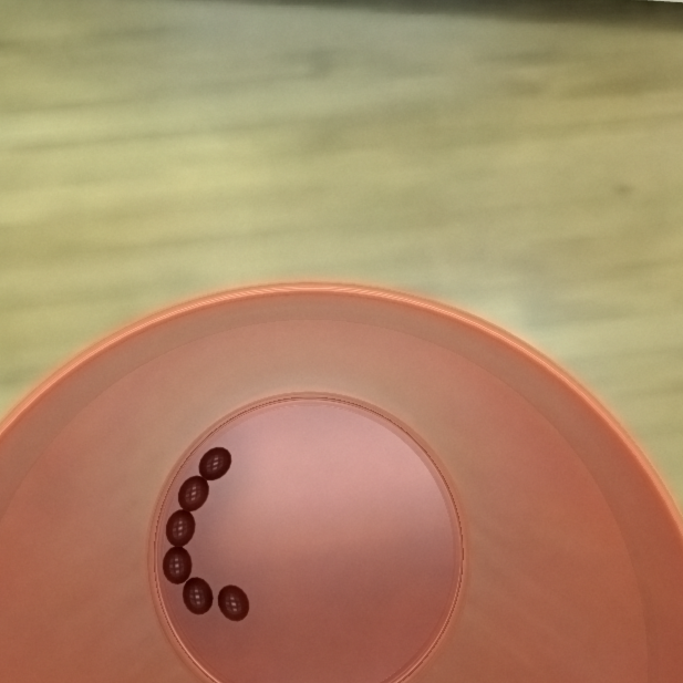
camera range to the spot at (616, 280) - 165 mm.
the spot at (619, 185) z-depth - 167 mm.
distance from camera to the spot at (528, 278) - 164 mm.
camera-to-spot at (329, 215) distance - 163 mm.
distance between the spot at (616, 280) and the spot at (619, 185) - 19 mm.
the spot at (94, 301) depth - 159 mm.
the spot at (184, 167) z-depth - 162 mm.
